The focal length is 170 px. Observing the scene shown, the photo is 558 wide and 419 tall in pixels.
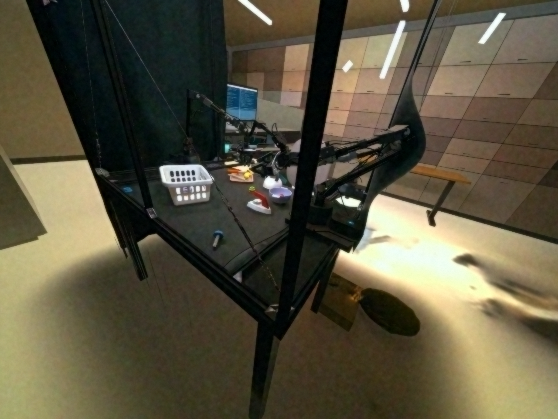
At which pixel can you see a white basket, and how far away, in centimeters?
[196, 187], 93.8 centimeters

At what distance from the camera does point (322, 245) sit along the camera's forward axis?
2.046ft

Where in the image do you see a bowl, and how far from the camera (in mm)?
(279, 200), 855 mm

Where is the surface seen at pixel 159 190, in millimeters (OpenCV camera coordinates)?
(-601, -93, 865)

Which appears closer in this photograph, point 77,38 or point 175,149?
point 77,38

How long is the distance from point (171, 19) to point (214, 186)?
0.949 m

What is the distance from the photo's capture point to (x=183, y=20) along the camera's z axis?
0.997 meters

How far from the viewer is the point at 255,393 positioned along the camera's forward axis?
596 millimetres

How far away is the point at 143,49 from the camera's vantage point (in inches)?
35.59

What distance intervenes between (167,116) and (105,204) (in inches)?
26.29

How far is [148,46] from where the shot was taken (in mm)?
917

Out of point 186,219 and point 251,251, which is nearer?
point 251,251

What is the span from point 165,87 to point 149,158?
448 millimetres

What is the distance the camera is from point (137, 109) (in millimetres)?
975

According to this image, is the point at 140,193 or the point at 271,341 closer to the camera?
the point at 271,341

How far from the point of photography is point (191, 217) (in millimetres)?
689

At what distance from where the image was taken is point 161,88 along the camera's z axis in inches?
41.42

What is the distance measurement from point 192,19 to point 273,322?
159.9 centimetres

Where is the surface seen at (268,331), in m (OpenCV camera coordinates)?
(-0.025, 0.289, 0.408)
